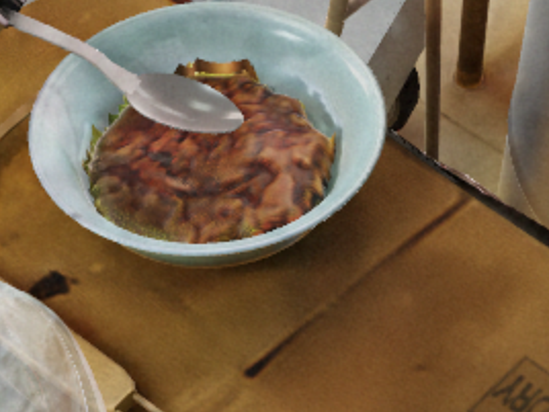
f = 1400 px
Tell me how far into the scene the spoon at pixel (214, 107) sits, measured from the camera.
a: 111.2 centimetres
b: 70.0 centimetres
b: 70.0 centimetres
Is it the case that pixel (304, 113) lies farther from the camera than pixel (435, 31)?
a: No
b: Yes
a: No
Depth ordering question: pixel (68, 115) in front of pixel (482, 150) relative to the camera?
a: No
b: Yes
b: Yes
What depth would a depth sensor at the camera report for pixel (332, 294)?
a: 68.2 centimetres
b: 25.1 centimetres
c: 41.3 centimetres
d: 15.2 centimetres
a: 68.2 centimetres
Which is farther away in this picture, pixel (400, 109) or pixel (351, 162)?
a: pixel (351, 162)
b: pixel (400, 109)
b: pixel (400, 109)
